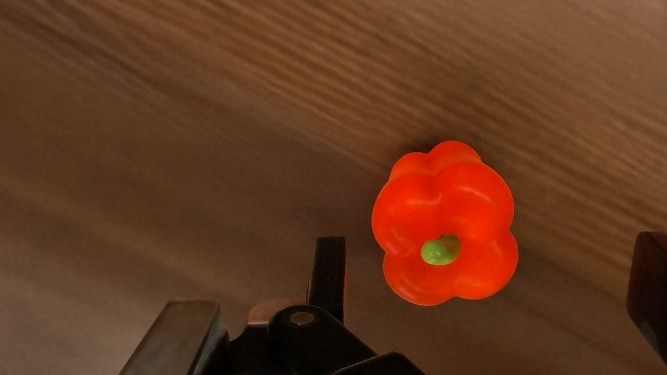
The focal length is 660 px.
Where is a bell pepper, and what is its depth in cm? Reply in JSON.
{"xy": [452, 210], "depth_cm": 20.5}
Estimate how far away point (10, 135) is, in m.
0.256
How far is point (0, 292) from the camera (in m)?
0.279
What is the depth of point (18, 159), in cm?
25.9
